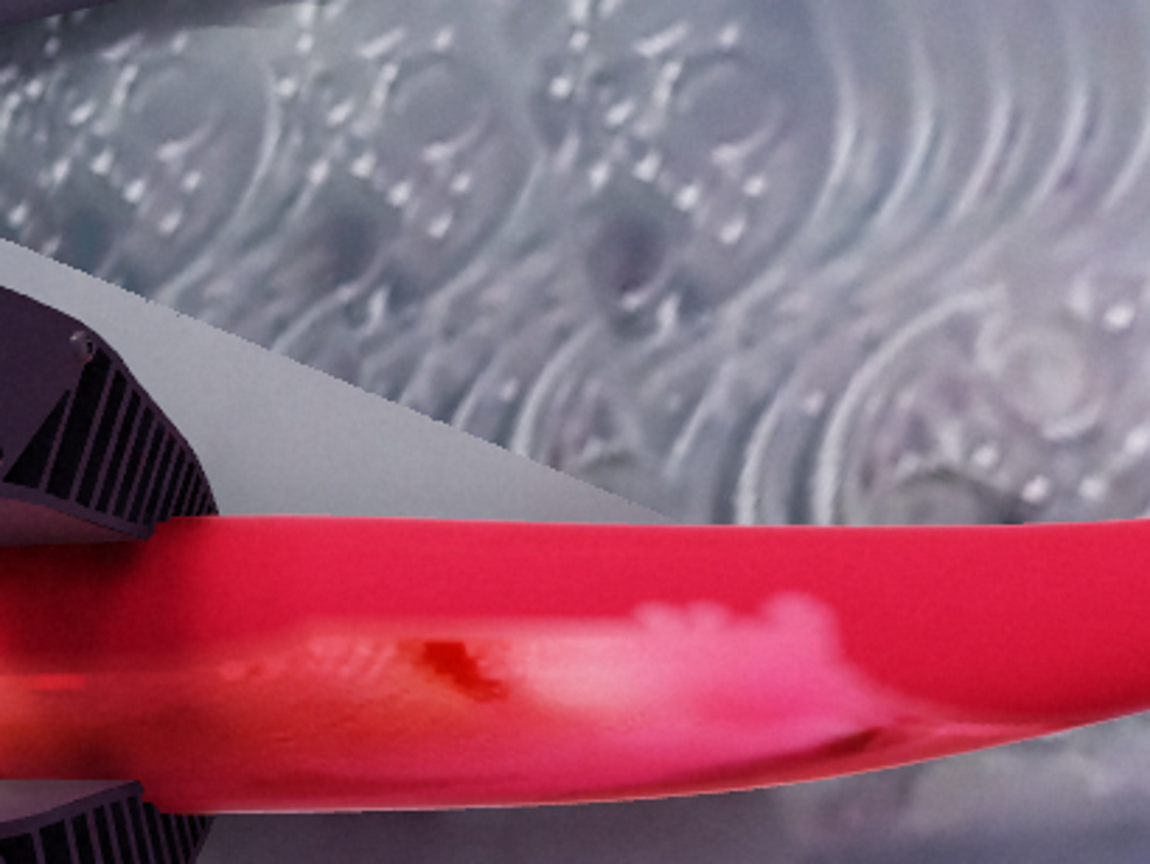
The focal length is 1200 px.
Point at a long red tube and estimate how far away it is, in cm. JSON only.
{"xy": [152, 683], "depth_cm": 14.7}
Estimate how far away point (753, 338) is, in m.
0.19
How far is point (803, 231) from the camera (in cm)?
19.3
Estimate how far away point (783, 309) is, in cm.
19.2
